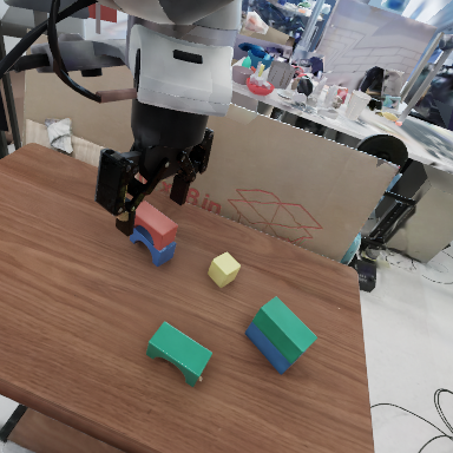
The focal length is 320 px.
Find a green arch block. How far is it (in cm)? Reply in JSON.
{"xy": [196, 355], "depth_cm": 31.6}
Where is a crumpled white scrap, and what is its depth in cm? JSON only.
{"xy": [56, 131], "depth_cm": 55.1}
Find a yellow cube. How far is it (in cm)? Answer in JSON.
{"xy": [224, 274], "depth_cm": 40.3}
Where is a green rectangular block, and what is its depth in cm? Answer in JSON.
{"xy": [289, 339], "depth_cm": 32.3}
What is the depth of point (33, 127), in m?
0.563
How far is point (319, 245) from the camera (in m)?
0.528
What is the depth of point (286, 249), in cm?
50.7
